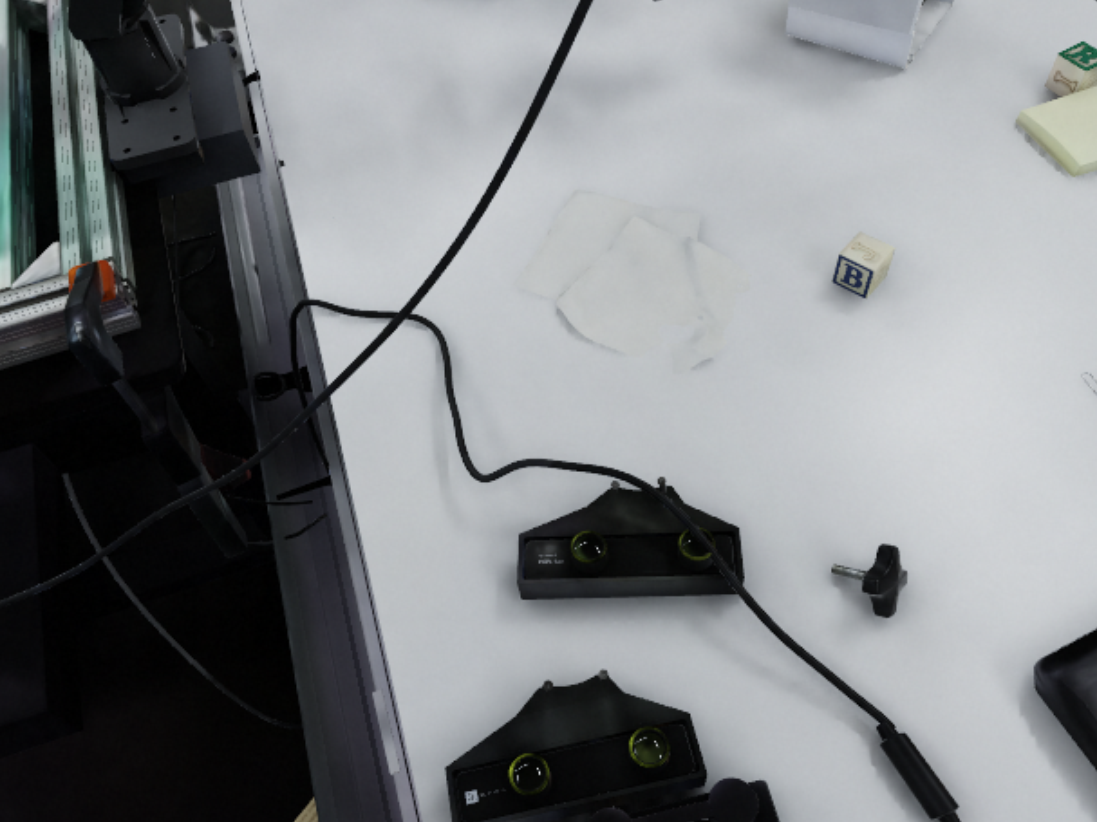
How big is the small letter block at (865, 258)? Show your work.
Physical size ~ 4.0 cm
Endpoints: (849, 290), (876, 238)
Apparent size = sqrt((876 - 849)**2 + (290 - 238)**2) = 59 px
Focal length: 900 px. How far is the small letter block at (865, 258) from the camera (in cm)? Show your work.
Distance = focal length * physical size / apparent size = 900 * 4.0 / 59 = 61.0 cm
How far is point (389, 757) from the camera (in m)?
0.731
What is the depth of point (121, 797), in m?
1.276
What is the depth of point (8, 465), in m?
1.338
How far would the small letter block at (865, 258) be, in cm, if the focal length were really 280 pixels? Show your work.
Distance = focal length * physical size / apparent size = 280 * 4.0 / 59 = 19.0 cm
